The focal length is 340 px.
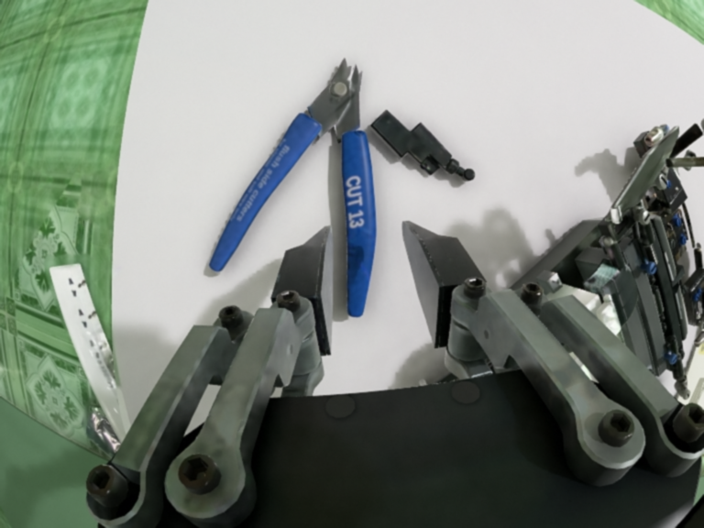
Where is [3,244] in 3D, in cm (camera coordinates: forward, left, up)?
(44.0, 71.2, 4.0)

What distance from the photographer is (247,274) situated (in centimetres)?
17.7

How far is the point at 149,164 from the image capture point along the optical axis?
17.0cm

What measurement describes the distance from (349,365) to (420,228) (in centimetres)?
9.7

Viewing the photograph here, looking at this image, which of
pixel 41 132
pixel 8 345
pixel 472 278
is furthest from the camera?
pixel 8 345

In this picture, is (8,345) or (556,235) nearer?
(556,235)

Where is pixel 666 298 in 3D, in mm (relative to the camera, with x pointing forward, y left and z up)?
(129, -169, -18)

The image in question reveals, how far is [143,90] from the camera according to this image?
6.45 inches

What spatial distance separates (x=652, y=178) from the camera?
3.86 inches

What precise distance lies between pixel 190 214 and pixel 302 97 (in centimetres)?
8.7

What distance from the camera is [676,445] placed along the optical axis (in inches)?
1.21

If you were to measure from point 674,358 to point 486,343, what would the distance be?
0.165m

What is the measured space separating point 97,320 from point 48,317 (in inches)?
5.98

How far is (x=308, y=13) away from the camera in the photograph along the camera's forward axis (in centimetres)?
15.9

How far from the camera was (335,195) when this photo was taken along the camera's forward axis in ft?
0.564

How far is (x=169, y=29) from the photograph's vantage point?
159 mm

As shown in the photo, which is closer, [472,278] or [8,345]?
[472,278]
